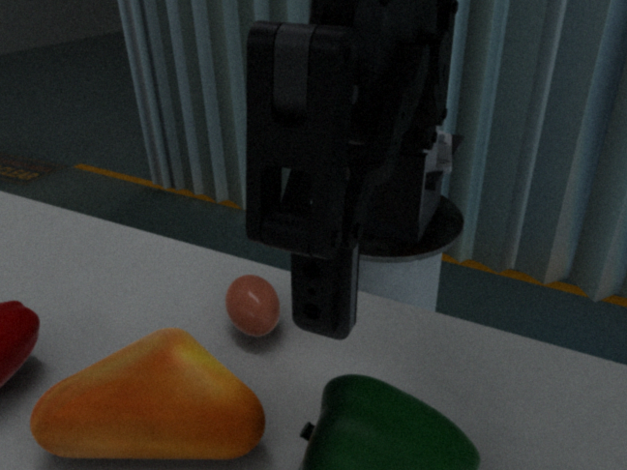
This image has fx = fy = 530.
> Is it the case that the orange triangular pastry at (176, 381) lies farther from the camera than the brown egg at (253, 305)? Reply YES or NO.
NO
> How much farther into the scene does the point at (83, 301) lie than the green bell pepper at (426, 458)?
0.232m
> How far back from the lens is the point at (522, 131)?
1.720m
> How much distance separates the camera from the point at (195, 416)?
0.303m
> Could you tell me how far apart the point at (83, 301) and the brown egg at (253, 305) really are?
0.173m
